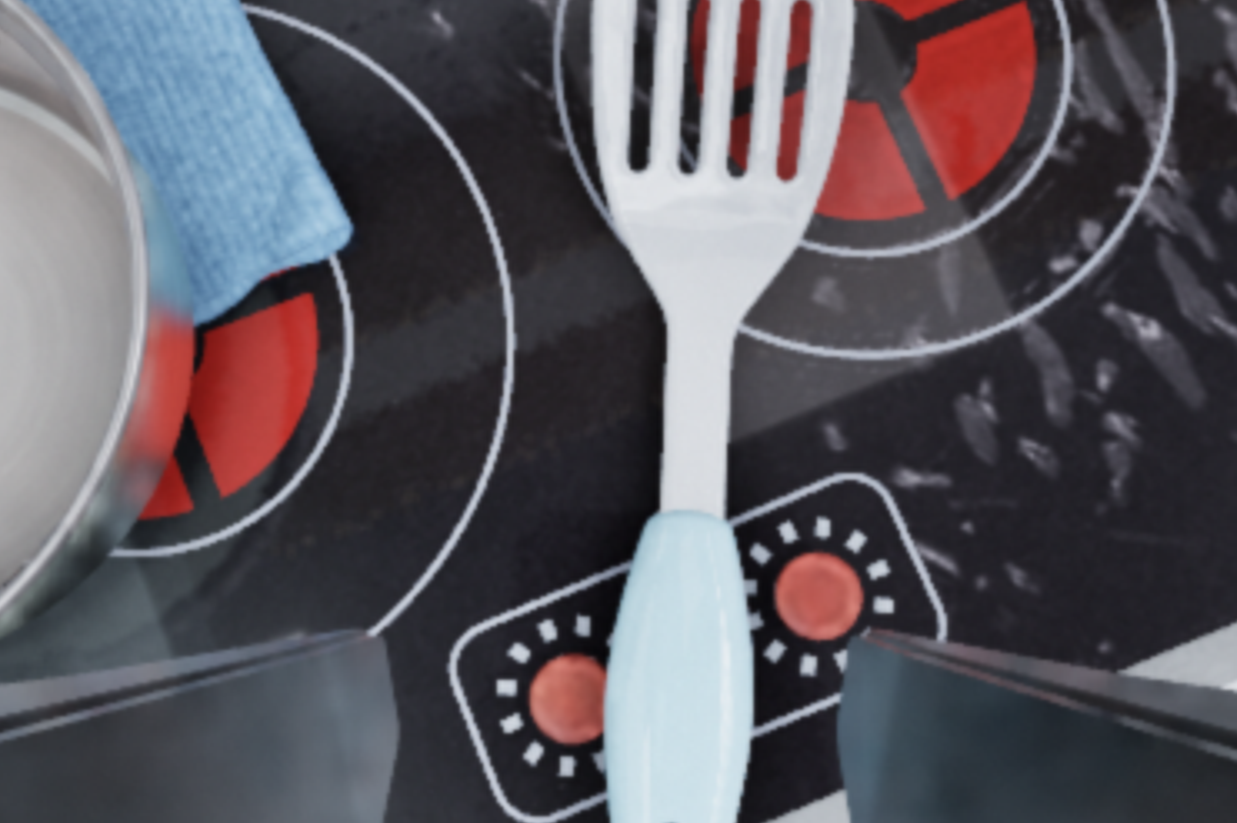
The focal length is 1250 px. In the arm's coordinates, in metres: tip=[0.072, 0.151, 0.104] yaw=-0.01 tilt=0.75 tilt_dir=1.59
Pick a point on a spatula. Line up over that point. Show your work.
Spatula: pixel (675, 771)
Where the gripper would land: (637, 636)
Offset right in the image: about 0.005 m
Offset up in the image: about -0.017 m
Image right, in the arm's axes = (cos(yaw), sin(yaw)) = (cos(-0.01), sin(-0.01)) = (1.000, -0.010)
Image up, in the arm's axes = (-sin(yaw), cos(yaw)) = (0.010, 1.000)
Move = offset right * image right + offset up * image up = 0.005 * (1.000, -0.010) + (-0.017) * (0.010, 1.000) = (0.005, -0.017) m
New position = tip + move = (0.072, 0.151) + (0.005, -0.017) = (0.077, 0.134) m
Distance to move = sqrt(0.005^2 + (-0.017)^2) = 0.018 m
Already lined up (within 0.02 m)? 0.018 < 0.02, so yes
